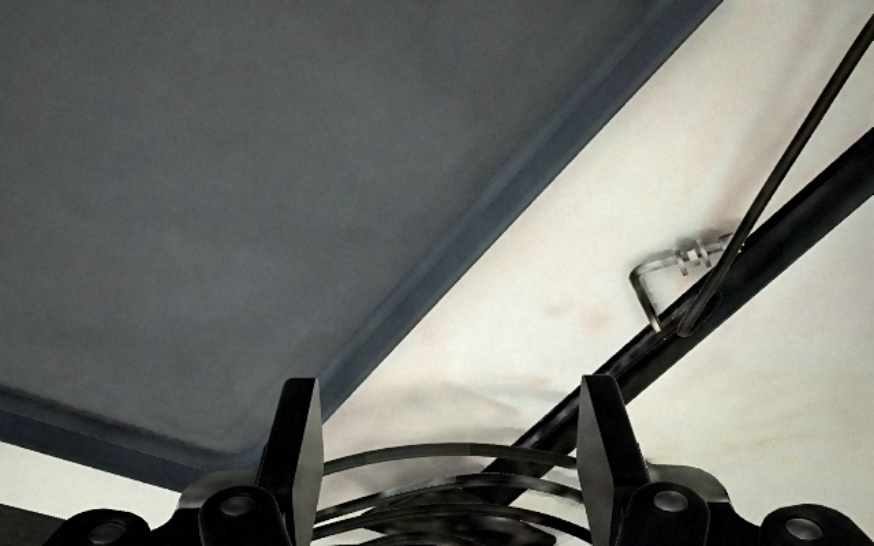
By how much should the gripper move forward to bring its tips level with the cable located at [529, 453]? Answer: 25.5 cm.
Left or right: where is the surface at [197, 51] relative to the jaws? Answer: Left.
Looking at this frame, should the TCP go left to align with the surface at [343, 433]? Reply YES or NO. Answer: YES.
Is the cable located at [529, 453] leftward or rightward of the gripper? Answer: Right.
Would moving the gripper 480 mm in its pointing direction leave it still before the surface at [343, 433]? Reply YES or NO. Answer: NO.
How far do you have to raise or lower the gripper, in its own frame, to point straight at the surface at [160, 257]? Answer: Down by 6.2 cm.
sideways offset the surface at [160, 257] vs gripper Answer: Left by 12.3 cm.
